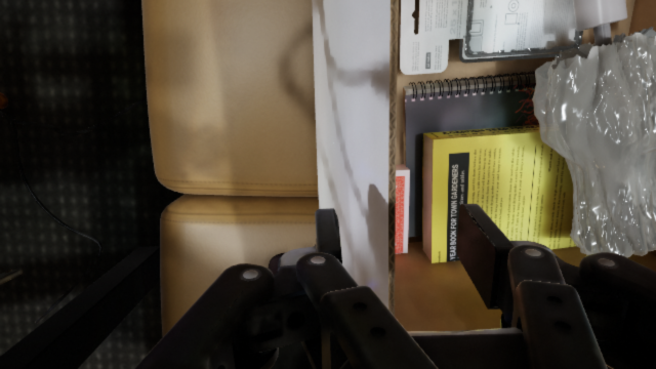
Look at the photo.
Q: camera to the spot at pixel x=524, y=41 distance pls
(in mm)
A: 409
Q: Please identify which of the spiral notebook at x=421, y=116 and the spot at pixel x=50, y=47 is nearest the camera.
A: spiral notebook at x=421, y=116
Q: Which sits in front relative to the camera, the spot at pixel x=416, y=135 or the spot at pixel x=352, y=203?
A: spot at pixel x=352, y=203
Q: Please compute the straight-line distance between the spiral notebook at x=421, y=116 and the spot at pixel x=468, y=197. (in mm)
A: 89
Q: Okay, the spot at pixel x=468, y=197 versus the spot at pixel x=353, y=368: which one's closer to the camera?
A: spot at pixel x=353, y=368
